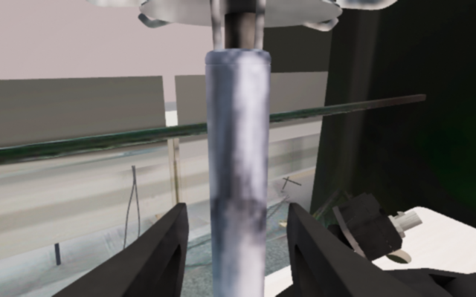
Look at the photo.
[request] Could you estimate how far point (381, 7) is from the fingertips of the gripper?
[reply] ~9.5 centimeters
[request] How should I move — left/right, up/down — so the gripper aims at point (146, 24)?
[reply] Left by 5.5 centimeters, up by 5.8 centimeters
[request] L/R offset to point (422, 293) from the tips?
[reply] Right by 11.5 centimeters
[request] For point (422, 293), give the up-or-down offset from the gripper's boresight in the wrist image.
[reply] Down by 8.8 centimeters
[request] Along the gripper's pointing direction, would point (422, 293) lie beyond a 6 centimeters advance? (yes/no)
[reply] No
[request] After a 6.1 centimeters push forward along its pointing axis, is the end effector still shy of point (146, 24)? (yes/no)
[reply] Yes
